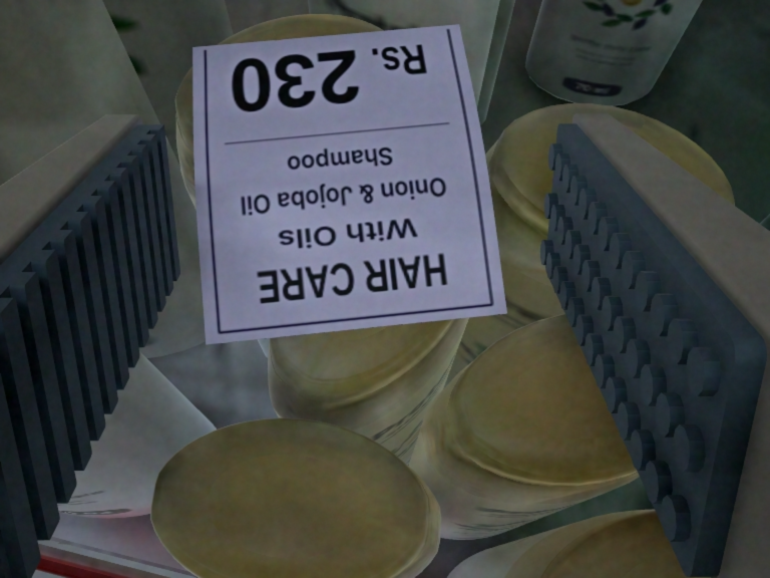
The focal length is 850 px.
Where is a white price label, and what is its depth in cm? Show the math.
Location: (383, 147)
Opposite edges: (195, 196), (487, 166)
Size in pixels = √((487 - 195)² + (196 - 166)²) = 294 px
Actual size ≈ 4.1 cm
Depth = focal length · actual size / size in pixels = 850 · 4.1 / 294 = 11.9 cm
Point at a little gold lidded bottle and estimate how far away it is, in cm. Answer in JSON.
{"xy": [274, 26], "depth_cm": 13.2}
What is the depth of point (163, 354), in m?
0.25
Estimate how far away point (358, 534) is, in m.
0.11
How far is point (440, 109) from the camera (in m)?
0.12
